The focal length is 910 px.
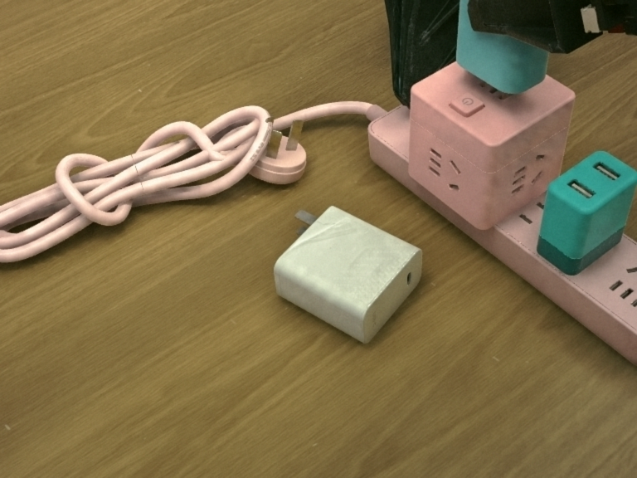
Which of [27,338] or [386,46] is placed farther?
[386,46]

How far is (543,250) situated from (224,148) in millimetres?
185

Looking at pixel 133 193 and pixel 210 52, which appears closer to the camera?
pixel 133 193

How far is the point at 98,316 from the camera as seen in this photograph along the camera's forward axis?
472 millimetres

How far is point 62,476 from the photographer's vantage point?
0.412 meters

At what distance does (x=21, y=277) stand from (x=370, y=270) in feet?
0.629

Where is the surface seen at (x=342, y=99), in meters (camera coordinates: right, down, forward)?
(0.015, -0.088, 0.579)

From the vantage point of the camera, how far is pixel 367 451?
1.350ft

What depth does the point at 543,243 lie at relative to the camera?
44.2 cm

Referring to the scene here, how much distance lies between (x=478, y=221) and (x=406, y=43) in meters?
0.109

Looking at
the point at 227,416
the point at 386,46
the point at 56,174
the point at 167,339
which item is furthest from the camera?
the point at 386,46

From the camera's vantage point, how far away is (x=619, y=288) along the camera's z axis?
43.3cm

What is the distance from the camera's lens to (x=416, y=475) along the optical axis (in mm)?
402

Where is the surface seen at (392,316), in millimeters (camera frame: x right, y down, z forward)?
(38, 39, 462)

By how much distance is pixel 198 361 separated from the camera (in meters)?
0.450

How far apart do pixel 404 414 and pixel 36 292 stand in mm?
207

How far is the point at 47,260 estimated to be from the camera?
50.1 cm
